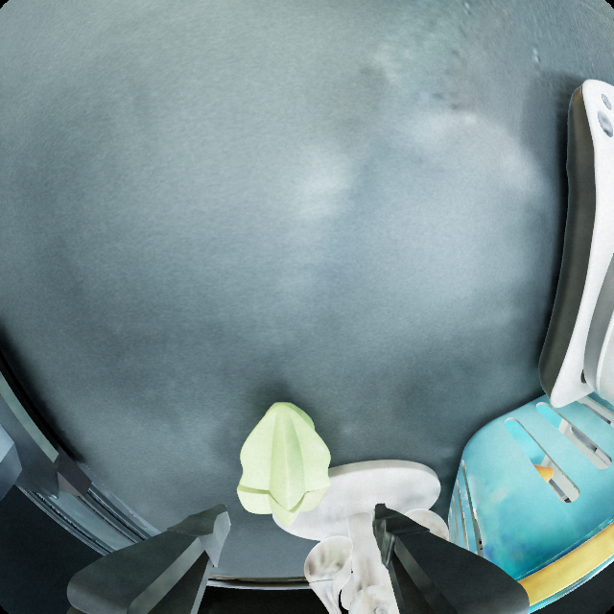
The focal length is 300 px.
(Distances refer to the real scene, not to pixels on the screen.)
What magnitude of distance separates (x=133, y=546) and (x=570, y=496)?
358 millimetres

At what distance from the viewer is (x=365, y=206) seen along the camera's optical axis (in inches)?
4.30

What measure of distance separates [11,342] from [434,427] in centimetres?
29.3

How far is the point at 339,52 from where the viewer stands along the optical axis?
82 millimetres

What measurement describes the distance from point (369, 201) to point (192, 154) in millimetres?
72

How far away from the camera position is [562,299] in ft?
0.357

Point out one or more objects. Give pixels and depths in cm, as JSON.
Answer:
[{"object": "ladle", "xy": [319, 558], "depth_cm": 13.6}]

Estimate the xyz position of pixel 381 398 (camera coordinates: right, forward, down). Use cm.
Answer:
(4.0, 15.1, 5.0)

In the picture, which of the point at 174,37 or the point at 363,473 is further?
the point at 363,473

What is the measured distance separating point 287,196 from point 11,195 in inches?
6.00

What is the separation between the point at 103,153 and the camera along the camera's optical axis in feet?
0.305

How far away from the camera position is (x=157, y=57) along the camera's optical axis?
0.078m

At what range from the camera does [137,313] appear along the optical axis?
0.125 metres

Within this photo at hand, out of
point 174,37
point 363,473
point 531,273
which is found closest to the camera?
point 174,37

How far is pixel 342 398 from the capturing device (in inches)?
5.89

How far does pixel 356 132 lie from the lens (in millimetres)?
97

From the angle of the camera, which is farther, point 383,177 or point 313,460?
point 313,460

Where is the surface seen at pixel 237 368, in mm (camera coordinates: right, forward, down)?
(-34, 139, 30)
